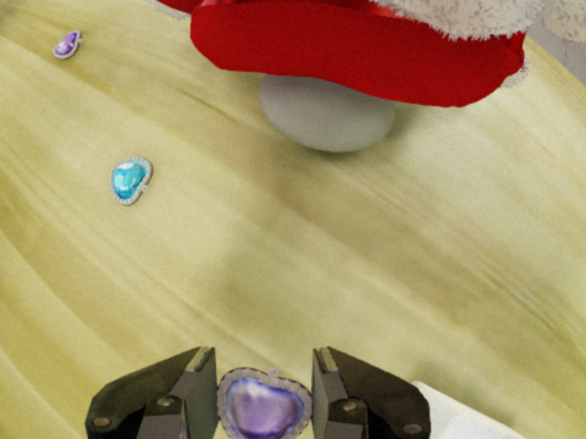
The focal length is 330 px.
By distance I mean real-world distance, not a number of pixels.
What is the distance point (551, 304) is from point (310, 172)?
19.6cm

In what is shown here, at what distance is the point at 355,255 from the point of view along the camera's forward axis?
190 millimetres

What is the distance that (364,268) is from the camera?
0.619 ft

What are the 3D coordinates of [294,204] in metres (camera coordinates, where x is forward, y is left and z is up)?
(0.196, -0.001, 0.009)

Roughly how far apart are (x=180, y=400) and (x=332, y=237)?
0.14m

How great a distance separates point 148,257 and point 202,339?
0.198ft

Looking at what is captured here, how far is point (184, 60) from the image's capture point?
0.22 meters

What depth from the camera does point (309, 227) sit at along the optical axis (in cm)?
19.3

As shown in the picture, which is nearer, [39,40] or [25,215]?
[25,215]

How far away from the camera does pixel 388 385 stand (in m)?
0.07

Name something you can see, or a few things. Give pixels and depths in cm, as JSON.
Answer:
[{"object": "purple pendant", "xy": [256, 424], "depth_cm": 9.2}, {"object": "blue pendant", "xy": [132, 182], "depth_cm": 19.3}]

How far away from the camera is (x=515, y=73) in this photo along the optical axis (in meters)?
0.12

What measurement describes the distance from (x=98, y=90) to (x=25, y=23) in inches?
7.48

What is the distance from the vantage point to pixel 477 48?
0.08m

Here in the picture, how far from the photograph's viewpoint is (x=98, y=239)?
0.634ft

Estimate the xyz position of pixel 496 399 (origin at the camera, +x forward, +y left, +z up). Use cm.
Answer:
(17.2, -14.0, -11.8)

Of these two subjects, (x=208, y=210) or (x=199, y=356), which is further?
(x=208, y=210)
